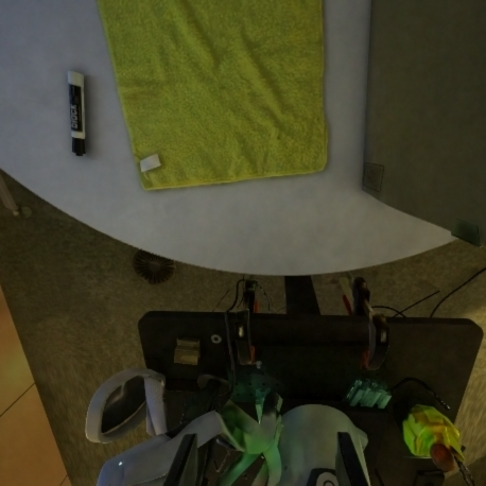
### Based on this wrist cam shot, is point (220, 90) left of where the TCP is now?
yes

### Please tell me how far I should go up or down in the end effector's frame to center on point (220, 90). Use m.
Move 0.312 meters up.

### Euclidean distance, fingertips → point (193, 114) (m)?
About 0.397 meters straight-line.

